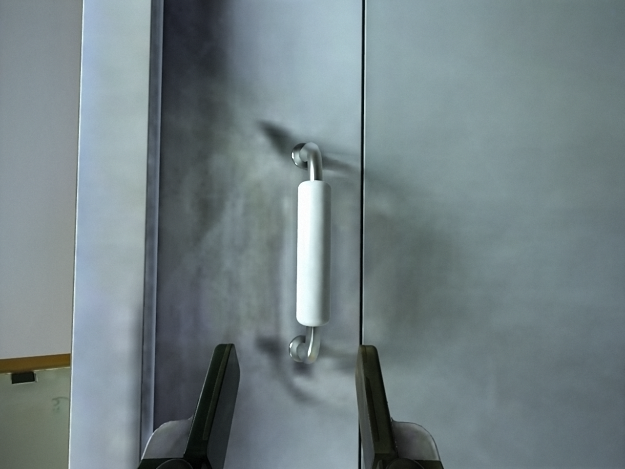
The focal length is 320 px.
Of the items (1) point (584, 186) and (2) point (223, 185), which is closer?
(2) point (223, 185)

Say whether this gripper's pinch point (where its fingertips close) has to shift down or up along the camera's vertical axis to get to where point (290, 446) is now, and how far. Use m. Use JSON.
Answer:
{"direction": "down", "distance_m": 0.079}

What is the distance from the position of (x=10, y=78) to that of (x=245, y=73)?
24.3 centimetres

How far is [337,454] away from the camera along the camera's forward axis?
20.0 centimetres

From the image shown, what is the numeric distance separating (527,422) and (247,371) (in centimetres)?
23.2

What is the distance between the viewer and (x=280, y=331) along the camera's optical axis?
0.189 metres

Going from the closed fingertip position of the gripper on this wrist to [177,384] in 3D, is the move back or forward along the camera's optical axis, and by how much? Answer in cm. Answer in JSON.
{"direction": "forward", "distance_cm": 4.6}

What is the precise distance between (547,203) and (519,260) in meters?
0.056

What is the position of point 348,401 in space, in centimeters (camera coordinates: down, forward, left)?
(10.7, 20.3, -2.3)

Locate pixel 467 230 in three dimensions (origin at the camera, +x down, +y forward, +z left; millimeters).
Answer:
(-3, 237, -115)

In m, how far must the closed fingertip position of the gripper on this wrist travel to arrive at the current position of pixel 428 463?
0.056

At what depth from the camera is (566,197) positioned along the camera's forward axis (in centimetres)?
27.3

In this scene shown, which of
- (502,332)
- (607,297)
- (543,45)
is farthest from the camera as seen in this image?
(607,297)

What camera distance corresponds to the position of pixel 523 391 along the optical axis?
0.252 m

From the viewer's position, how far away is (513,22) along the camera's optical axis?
0.841 feet

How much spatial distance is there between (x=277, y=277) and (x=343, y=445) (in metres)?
0.116

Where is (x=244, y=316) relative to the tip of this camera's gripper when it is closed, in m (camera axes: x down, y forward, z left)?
(-0.001, 0.058, 0.033)

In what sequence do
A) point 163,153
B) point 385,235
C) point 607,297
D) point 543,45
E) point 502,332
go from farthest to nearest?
point 607,297, point 543,45, point 502,332, point 385,235, point 163,153

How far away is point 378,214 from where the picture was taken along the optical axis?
21.2cm

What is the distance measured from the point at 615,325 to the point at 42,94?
0.557m

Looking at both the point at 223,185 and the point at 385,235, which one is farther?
the point at 385,235

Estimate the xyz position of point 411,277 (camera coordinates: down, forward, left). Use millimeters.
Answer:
(30, 220, -69)

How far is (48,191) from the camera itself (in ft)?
0.881

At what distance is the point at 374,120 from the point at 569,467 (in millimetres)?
329

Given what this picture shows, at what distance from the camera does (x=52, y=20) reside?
295 millimetres

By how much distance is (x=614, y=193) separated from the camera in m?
0.294
